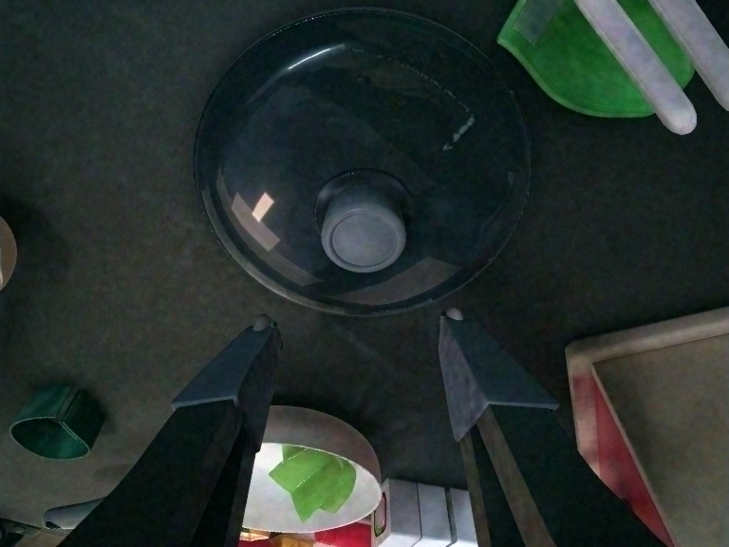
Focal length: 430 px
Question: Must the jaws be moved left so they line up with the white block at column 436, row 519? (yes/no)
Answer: no

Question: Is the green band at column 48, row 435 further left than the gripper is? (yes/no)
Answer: yes

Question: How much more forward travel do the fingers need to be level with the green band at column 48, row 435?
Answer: 52mm

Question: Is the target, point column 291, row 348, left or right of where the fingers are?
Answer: left

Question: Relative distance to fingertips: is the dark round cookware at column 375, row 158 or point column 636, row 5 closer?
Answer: the dark round cookware at column 375, row 158

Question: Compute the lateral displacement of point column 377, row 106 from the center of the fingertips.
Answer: right 5mm

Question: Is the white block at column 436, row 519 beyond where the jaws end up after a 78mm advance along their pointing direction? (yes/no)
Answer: no

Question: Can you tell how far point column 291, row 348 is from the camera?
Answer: 213mm

